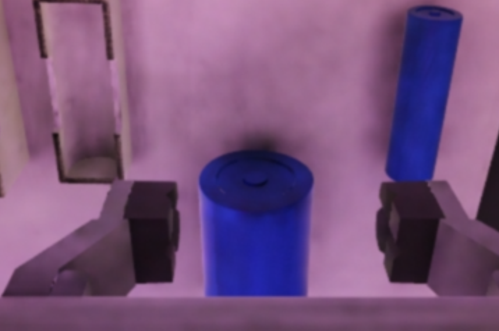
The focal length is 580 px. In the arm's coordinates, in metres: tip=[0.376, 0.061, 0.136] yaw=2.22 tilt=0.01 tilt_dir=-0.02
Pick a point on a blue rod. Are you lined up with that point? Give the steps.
Blue rod: at (417, 63)
Where the gripper would land: (272, 130)
Gap right in the image ≈ 0.036 m
Gap up in the image ≈ 0.026 m
Image right, in the arm's axes = (cos(yaw), sin(yaw)) = (cos(2.22), sin(2.22)) = (-0.605, 0.797)
Image up, in the arm's axes = (-sin(yaw), cos(yaw)) = (-0.797, -0.605)
Move = gap right · image right + gap up · image up = 0.036 · (-0.605, 0.797) + 0.026 · (-0.797, -0.605) = (-0.043, 0.013) m
New position = tip + move = (0.376, 0.061) + (-0.043, 0.013) = (0.333, 0.074) m
Distance to move = √((-0.043)² + 0.013²) = 0.045 m
Lined up (within 0.02 m)? 0.045 ≥ 0.02, so no
